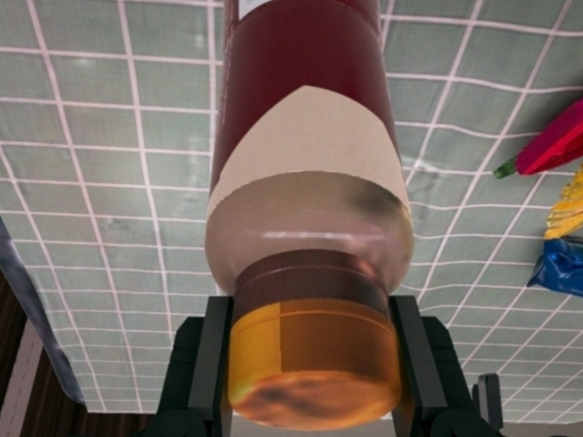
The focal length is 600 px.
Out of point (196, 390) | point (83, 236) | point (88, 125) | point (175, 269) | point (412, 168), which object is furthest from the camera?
point (175, 269)

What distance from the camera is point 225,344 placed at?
0.14m

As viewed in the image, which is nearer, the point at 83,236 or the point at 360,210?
the point at 360,210

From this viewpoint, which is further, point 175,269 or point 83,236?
point 175,269

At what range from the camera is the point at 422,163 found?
42.1 centimetres

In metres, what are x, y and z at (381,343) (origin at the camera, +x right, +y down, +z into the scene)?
(0.019, 0.027, 0.130)

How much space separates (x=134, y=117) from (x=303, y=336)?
292mm

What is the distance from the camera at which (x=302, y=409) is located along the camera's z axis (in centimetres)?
13.8

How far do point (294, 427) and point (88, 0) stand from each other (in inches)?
10.20

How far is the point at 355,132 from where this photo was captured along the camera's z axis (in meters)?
0.15

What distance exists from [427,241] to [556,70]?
0.18m

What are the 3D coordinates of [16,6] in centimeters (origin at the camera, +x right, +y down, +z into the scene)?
(-14.6, -11.2, 31.8)

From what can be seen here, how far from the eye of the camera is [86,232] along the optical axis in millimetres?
483

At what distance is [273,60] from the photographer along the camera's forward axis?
0.549 feet

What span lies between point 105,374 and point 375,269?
2.117 feet

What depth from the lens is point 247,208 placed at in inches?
5.55

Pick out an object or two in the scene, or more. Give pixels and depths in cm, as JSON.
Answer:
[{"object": "bottle", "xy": [289, 52], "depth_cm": 16.8}]

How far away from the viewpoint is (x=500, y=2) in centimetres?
31.9
